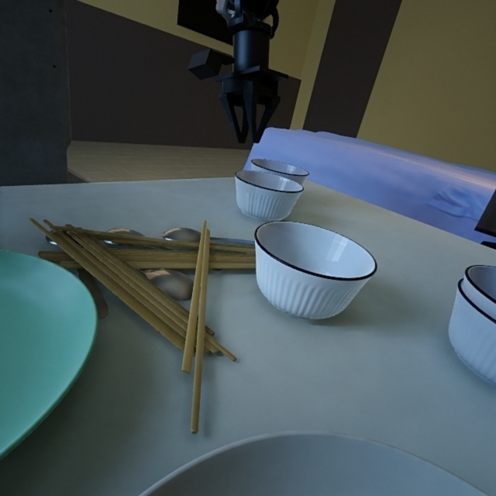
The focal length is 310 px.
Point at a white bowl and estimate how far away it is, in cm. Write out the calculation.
Position in the image: (260, 192)
Endpoints: (236, 191), (296, 203)
Apparent size = √((296 - 236)² + (203 - 191)²) = 61 px
Real size ≈ 9.5 cm
Distance from the camera = focal length · real size / apparent size = 310 · 9.5 / 61 = 48.3 cm
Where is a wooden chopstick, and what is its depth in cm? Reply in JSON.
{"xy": [101, 246], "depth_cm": 29.1}
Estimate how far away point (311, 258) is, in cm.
33.6
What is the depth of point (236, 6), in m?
0.43
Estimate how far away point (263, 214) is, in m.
0.47
